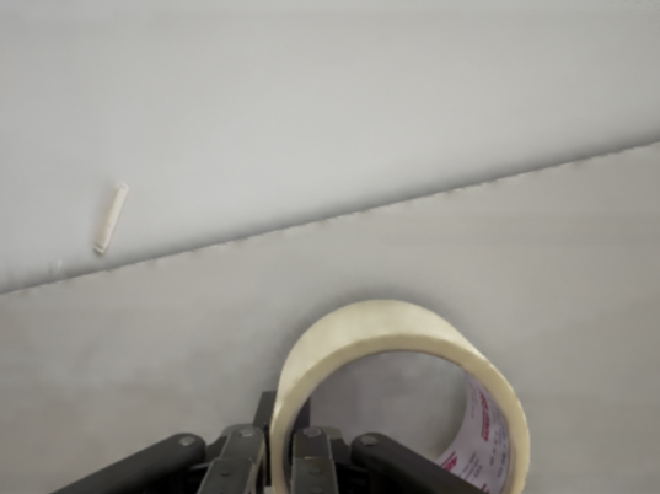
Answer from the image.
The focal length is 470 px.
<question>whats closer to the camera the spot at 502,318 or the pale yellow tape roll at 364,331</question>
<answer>The pale yellow tape roll at 364,331</answer>
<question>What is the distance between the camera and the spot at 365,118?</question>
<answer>216 mm</answer>
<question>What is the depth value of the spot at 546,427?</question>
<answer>224 mm</answer>
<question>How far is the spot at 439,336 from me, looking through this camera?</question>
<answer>159 mm</answer>
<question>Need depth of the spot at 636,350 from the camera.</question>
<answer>221 mm</answer>
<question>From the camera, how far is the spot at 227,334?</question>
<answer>215 mm</answer>
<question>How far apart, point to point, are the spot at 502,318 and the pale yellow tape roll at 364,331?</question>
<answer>87 mm</answer>
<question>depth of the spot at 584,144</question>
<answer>221 mm</answer>
